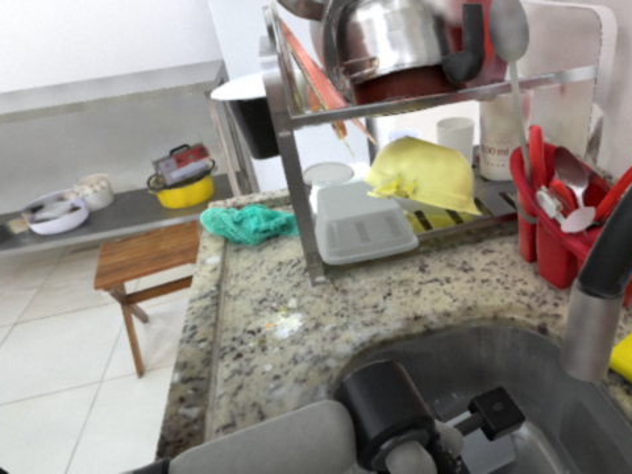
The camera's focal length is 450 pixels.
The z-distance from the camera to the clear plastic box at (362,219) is 0.550 metres.
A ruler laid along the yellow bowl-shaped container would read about 0.152 metres.
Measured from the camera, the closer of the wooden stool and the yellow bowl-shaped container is the yellow bowl-shaped container.
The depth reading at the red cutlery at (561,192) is 0.461 metres.
